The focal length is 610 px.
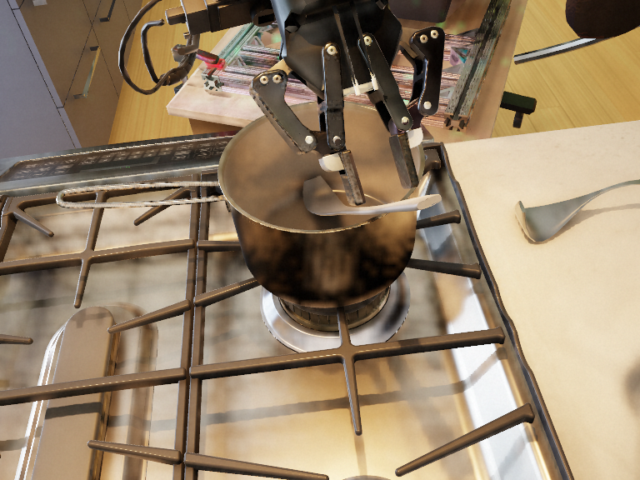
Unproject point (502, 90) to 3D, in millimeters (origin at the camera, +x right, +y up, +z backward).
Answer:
(326, 267, -1083)

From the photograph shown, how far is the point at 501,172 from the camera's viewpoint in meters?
0.707

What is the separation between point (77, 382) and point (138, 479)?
9.8cm

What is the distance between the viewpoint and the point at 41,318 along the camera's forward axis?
65.0 centimetres

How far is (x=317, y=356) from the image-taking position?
50.3 cm

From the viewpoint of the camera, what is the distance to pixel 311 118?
0.580 m

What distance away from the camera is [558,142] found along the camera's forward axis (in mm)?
736

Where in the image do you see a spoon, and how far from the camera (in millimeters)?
(322, 196), 626 millimeters

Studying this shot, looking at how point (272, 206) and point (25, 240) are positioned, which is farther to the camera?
point (25, 240)

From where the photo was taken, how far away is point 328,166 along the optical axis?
405 millimetres

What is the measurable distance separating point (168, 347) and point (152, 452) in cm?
16.6

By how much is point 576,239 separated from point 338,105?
353 mm

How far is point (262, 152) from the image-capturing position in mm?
580

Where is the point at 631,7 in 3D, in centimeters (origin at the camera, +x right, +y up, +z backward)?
(14.7, 11.0, -28.6)

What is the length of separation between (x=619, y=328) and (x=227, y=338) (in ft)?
1.217

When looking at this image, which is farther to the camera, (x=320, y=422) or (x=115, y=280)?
(x=115, y=280)

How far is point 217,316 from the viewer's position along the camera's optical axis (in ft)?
2.082

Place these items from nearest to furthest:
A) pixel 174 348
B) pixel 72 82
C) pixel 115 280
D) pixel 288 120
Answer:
pixel 288 120, pixel 174 348, pixel 115 280, pixel 72 82
